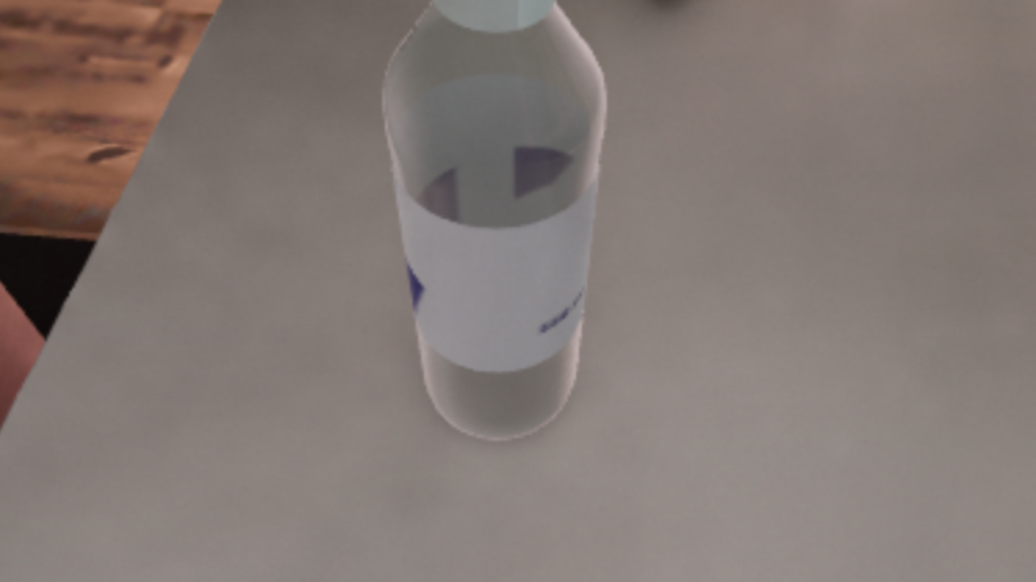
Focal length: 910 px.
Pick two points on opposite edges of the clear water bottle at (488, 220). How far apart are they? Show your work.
Physical size ≈ 5.6 cm
Endpoints: (399, 218), (592, 223)
Apparent size = √((592 - 399)² + (223 - 218)²) = 193 px
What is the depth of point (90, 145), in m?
1.368
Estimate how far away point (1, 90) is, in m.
1.416
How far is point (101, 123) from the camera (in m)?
1.397
